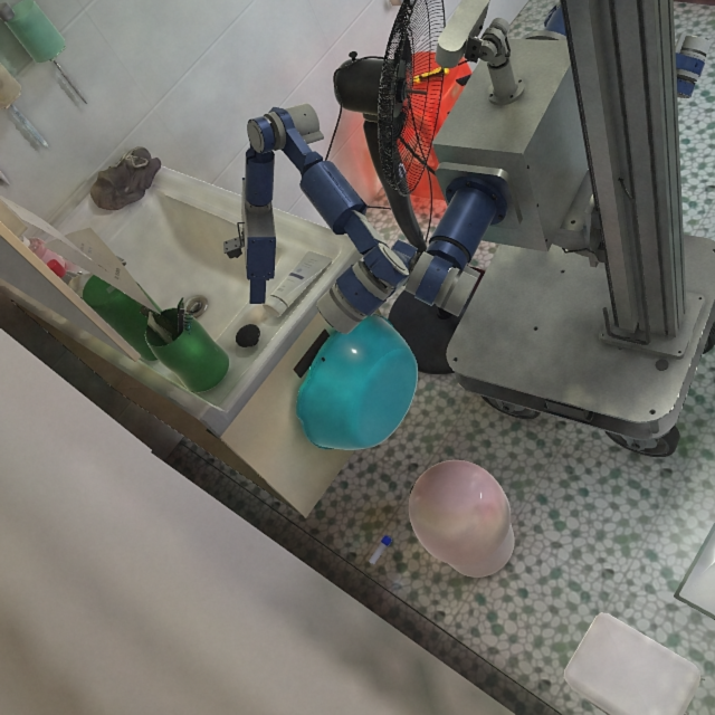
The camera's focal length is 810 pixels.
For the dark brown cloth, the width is 0.4 ft.
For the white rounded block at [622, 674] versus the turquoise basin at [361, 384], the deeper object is the turquoise basin.
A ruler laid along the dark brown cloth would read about 0.6 ft.
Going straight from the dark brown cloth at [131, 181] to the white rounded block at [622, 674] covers 5.0 ft.
